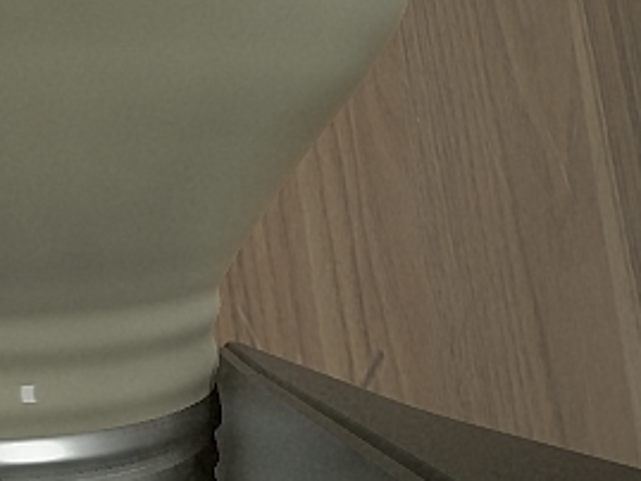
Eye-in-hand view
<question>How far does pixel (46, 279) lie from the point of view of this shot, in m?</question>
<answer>0.066 m</answer>
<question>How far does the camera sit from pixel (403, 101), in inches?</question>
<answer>13.8 in</answer>
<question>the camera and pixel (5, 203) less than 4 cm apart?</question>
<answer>No</answer>
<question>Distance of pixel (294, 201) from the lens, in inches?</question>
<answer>12.6 in</answer>
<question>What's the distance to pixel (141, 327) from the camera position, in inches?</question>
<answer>2.9 in</answer>
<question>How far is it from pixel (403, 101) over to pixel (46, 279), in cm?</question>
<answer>29.0 cm</answer>
